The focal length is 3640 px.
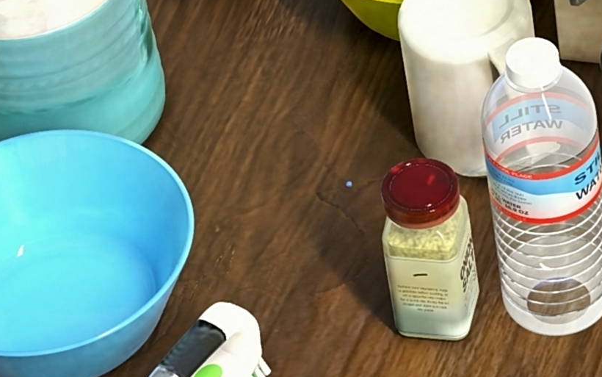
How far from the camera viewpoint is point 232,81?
2.250m

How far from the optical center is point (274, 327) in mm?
2101

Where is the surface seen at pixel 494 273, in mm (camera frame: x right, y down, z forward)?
(112, 49, 2109)

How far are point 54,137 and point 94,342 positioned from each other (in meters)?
0.168

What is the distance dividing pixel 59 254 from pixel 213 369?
15.8 cm

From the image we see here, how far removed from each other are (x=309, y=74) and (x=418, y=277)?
0.246 metres

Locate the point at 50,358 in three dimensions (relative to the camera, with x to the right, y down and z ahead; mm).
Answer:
(-140, 95, 2027)

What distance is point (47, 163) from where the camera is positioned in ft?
7.042

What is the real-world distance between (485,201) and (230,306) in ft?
0.652

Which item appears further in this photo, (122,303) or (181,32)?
(181,32)

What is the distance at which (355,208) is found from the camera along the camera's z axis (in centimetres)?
216.0

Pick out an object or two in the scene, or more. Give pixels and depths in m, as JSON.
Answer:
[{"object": "blue bowl", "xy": [92, 264], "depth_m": 2.149}, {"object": "jar", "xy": [441, 285], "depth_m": 2.040}, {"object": "plastic water bottle", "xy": [540, 242], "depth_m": 2.007}]

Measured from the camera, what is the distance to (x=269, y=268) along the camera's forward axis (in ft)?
7.003

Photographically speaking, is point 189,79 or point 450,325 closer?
point 450,325

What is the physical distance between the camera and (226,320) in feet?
6.631

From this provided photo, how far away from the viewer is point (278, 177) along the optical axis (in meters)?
2.186

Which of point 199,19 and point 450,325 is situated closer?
point 450,325

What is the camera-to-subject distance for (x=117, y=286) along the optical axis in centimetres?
213.4
